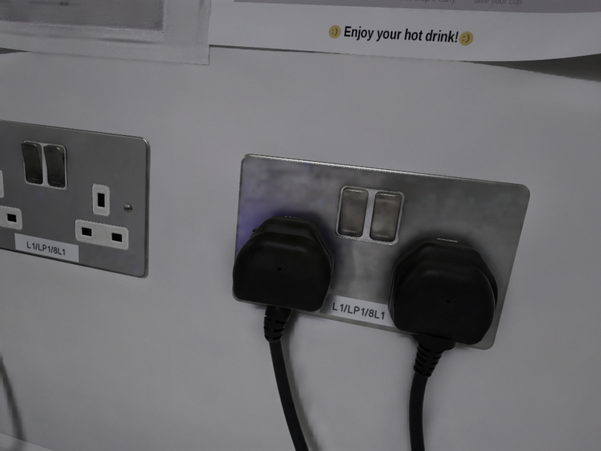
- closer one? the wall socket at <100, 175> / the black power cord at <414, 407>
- The black power cord
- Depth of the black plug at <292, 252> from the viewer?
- About 0.176 m
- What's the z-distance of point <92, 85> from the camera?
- About 0.211 m
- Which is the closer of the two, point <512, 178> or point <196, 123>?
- Point <512, 178>
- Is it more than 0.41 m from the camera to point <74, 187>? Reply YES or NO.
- NO
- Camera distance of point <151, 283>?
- About 0.228 m
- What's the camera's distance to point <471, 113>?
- About 0.170 m
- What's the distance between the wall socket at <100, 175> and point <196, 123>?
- About 0.072 m
